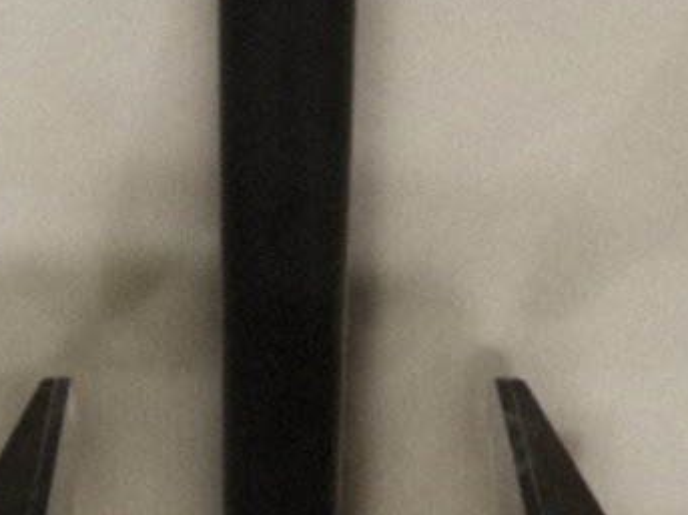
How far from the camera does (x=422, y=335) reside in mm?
145

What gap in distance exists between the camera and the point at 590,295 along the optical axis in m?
0.14

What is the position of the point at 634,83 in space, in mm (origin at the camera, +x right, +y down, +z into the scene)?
(23, -14, 133)

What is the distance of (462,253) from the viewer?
141mm

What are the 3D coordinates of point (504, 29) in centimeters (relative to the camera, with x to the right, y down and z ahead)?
(1.3, -1.8, 13.0)

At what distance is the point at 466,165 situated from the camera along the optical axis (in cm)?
13.6

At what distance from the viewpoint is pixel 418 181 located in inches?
5.39

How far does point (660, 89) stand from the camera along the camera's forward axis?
13.3cm

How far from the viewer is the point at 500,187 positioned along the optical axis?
137 millimetres

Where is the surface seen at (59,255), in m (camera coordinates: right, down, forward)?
(-0.024, 0.000, 0.139)

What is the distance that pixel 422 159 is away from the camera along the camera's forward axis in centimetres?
13.6

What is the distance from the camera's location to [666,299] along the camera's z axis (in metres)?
0.14
